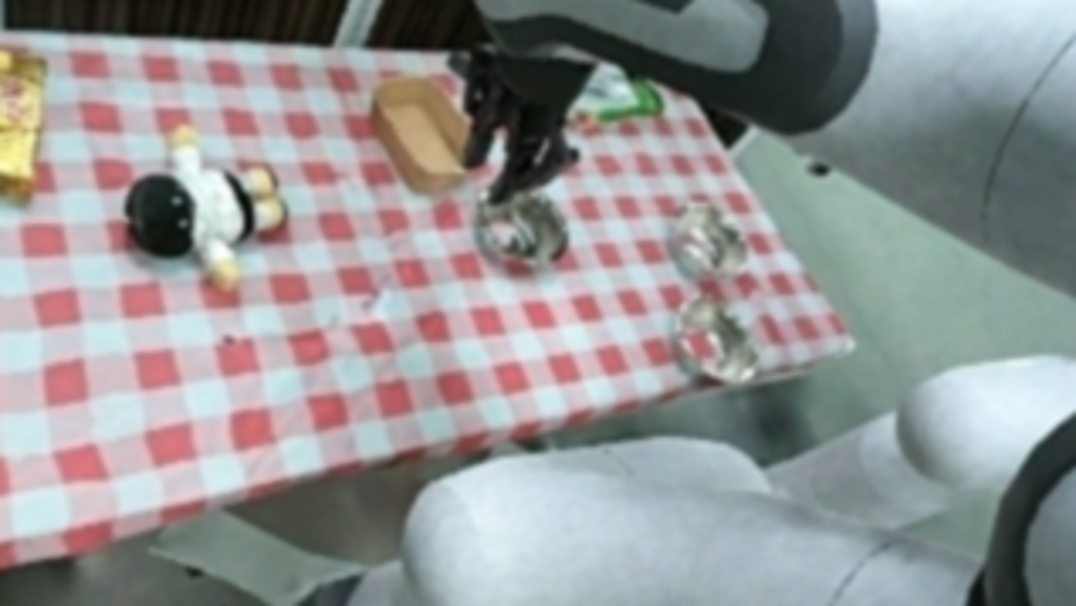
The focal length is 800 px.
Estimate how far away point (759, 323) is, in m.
1.217
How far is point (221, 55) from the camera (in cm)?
102.9
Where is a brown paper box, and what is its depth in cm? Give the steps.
Pixel: (428, 157)
Endpoints: (391, 78), (456, 187)
Apparent size = √((456 − 391)² + (187 − 78)²) = 127 px
Actual size ≈ 17.4 cm
Depth = focal length × actual size / apparent size = 800 × 17.4 / 127 = 109.6 cm
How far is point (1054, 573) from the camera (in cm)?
19.2
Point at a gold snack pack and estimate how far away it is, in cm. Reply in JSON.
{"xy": [11, 143], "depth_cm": 80.2}
